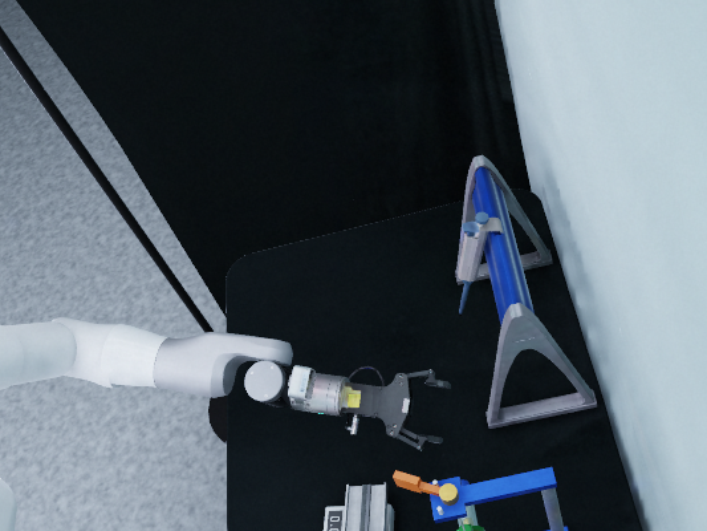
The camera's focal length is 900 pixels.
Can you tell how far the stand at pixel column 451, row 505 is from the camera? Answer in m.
0.98 m
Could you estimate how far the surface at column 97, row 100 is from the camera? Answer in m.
1.74 m
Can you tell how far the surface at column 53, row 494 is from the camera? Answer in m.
2.39 m
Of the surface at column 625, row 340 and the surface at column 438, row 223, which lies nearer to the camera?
the surface at column 625, row 340
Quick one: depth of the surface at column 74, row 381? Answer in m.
2.61 m
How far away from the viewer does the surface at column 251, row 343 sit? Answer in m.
1.32 m
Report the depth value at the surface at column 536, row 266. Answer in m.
1.51 m
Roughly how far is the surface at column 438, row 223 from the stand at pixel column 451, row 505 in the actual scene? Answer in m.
0.74 m
